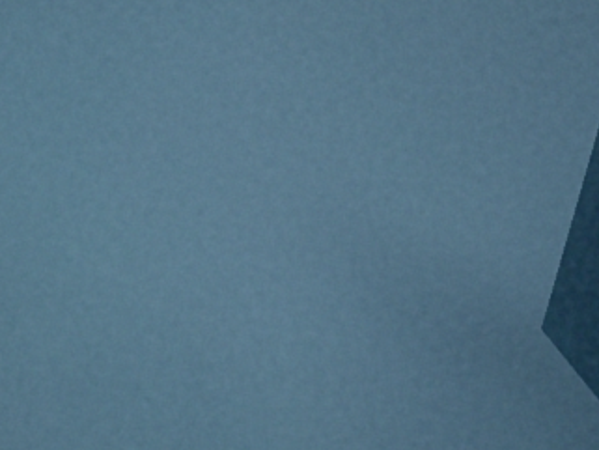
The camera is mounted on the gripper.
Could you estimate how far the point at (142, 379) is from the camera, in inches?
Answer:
8.6 inches.
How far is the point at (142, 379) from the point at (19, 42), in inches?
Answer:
5.9 inches.
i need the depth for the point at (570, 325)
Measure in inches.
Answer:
3.1 inches.
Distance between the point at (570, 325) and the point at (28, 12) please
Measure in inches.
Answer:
10.0 inches.
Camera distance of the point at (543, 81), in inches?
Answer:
11.6 inches.
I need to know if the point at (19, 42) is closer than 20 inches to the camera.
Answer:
Yes.
